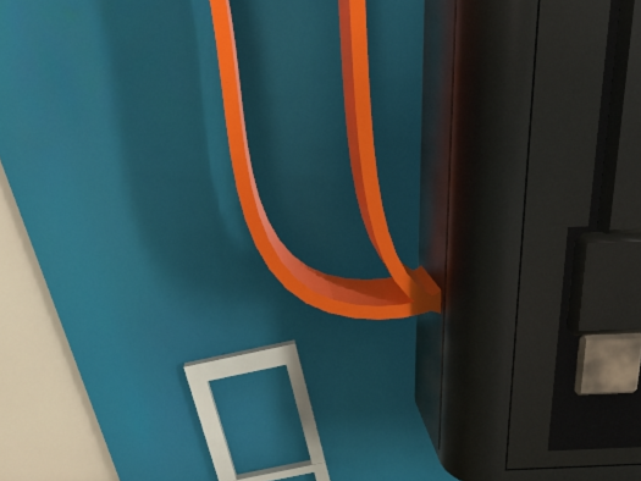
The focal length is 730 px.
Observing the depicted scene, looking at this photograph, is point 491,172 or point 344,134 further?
point 344,134

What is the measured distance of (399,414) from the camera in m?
0.101

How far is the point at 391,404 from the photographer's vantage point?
0.101 metres

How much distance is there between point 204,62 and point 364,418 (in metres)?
0.052

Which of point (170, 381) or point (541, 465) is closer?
point (541, 465)

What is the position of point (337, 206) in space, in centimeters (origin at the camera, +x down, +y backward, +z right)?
(-0.4, -9.2, 0.2)

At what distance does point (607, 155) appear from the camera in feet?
0.222

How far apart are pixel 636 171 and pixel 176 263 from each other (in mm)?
54

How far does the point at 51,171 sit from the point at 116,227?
0.010 metres

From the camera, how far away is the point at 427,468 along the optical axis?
10.4 cm

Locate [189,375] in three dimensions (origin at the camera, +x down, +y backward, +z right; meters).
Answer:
(0.018, -0.095, -0.017)

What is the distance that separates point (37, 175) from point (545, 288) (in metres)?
0.060

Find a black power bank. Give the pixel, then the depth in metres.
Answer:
(470, 16), 0.066 metres

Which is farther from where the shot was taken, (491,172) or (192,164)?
(192,164)

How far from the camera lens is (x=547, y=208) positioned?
6.9 centimetres

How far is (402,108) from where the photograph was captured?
0.293ft

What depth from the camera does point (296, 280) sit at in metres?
0.077

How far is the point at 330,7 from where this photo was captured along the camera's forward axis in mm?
85
